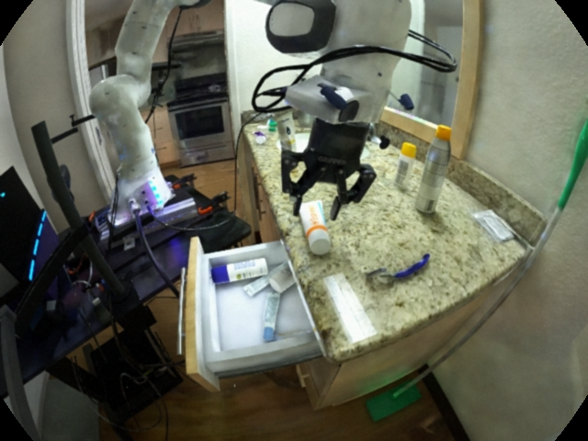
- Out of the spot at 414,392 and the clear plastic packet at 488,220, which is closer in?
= clear plastic packet at 488,220
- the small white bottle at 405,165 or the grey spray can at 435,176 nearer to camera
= grey spray can
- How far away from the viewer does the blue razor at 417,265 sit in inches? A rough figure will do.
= 13
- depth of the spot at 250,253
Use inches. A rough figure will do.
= 20
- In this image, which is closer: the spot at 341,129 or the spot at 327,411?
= spot at 341,129
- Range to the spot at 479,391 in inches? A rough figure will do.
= 19
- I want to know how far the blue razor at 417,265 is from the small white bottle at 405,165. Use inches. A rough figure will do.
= 12
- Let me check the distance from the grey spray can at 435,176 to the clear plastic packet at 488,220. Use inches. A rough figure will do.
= 8
